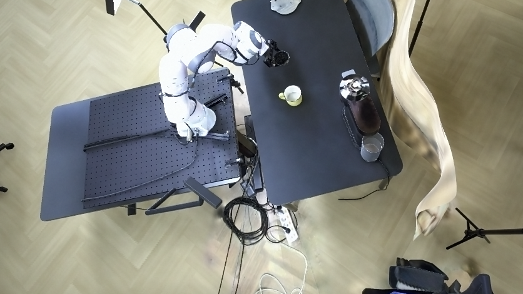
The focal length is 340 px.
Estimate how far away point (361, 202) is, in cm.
233.4
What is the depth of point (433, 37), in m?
2.699
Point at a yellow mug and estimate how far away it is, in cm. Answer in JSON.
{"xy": [293, 97], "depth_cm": 187.6}
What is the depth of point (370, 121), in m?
1.475
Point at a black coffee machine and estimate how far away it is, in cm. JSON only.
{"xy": [356, 85], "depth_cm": 152.1}
